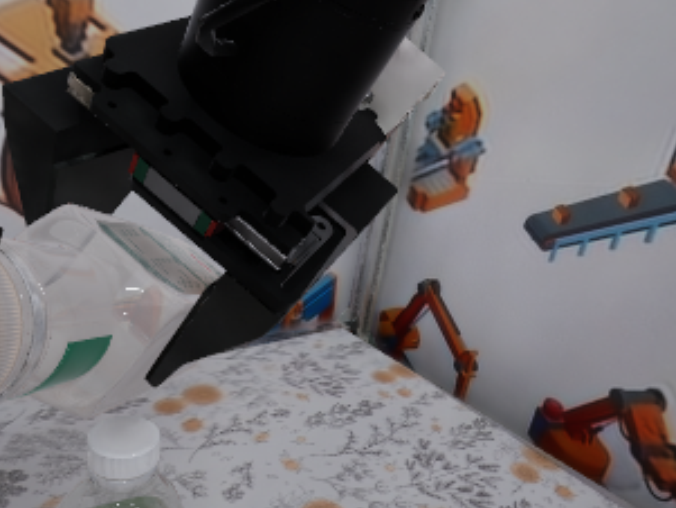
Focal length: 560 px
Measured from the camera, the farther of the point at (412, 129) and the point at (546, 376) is the point at (412, 129).
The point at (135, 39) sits 171 mm from the camera.
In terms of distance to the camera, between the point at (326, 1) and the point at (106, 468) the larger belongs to the point at (106, 468).
